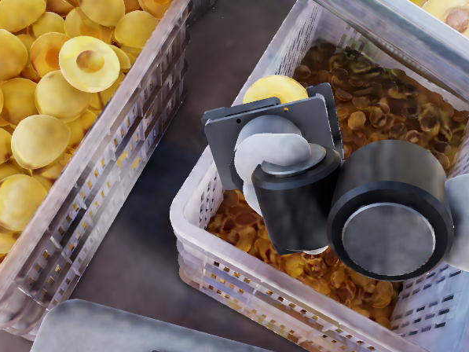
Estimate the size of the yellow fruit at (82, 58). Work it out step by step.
True size ~ 7.2 cm
Endpoints: (66, 41), (110, 86)
Apparent size = sqrt((110 - 66)**2 + (86 - 41)**2) = 63 px
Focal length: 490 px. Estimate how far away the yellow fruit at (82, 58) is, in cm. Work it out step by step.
Distance = focal length * true size / apparent size = 490 * 7.2 / 63 = 56.0 cm
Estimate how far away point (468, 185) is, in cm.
25.4
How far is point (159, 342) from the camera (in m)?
0.56
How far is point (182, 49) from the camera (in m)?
0.77
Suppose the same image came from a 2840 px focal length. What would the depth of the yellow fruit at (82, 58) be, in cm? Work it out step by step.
Distance = focal length * true size / apparent size = 2840 * 7.2 / 63 = 324.6 cm
